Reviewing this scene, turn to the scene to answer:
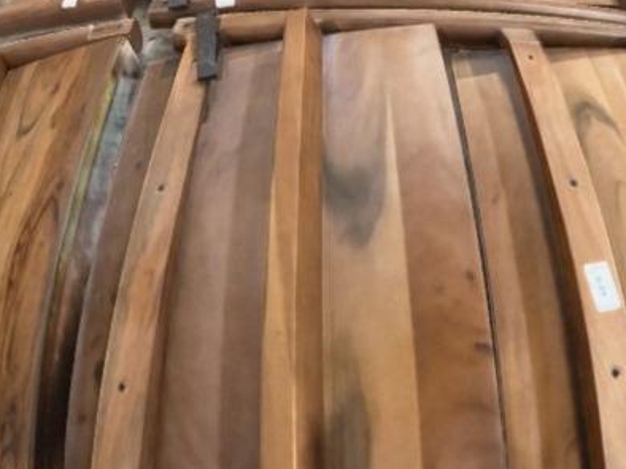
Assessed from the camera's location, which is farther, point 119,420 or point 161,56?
point 161,56

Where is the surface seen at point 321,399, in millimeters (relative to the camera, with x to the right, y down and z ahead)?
(4, 103, 291)

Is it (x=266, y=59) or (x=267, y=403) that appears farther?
(x=266, y=59)

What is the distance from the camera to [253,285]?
0.339 m

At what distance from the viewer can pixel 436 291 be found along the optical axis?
0.311 metres

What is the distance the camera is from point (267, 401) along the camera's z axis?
0.872 ft

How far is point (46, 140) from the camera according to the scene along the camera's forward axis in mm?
402

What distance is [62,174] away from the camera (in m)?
0.377

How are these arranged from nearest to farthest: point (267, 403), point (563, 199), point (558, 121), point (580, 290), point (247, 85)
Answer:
1. point (267, 403)
2. point (580, 290)
3. point (563, 199)
4. point (558, 121)
5. point (247, 85)

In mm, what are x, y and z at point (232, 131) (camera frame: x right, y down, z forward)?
(-70, -89, 410)

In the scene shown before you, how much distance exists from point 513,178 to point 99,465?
38.5 centimetres

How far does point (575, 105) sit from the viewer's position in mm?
406

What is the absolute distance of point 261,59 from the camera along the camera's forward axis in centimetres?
44.9

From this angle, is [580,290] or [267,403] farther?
[580,290]

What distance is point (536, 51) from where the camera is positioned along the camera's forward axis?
43.7 centimetres

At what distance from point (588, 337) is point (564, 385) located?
0.039 metres

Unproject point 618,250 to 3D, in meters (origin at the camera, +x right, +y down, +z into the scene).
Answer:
(0.244, 0.017, 0.335)

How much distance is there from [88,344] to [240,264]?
13.7 cm

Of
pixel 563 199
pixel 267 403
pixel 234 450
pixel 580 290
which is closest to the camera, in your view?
pixel 267 403

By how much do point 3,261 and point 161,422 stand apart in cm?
18.8

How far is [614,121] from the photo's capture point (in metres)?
0.390

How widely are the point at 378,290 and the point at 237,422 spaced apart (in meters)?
0.128

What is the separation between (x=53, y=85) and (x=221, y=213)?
9.95 inches
